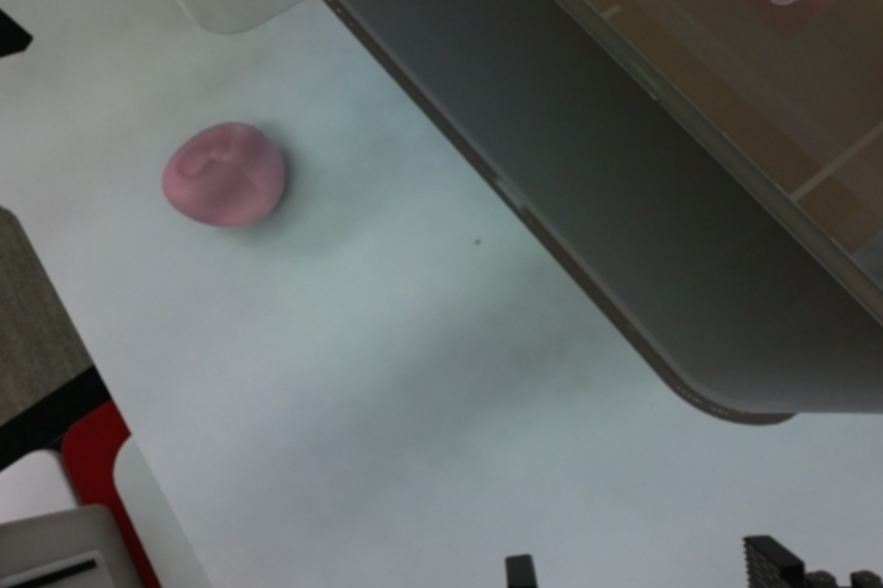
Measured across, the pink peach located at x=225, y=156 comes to 63 millimeters.
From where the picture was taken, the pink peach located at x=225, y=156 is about 330 millimeters away.
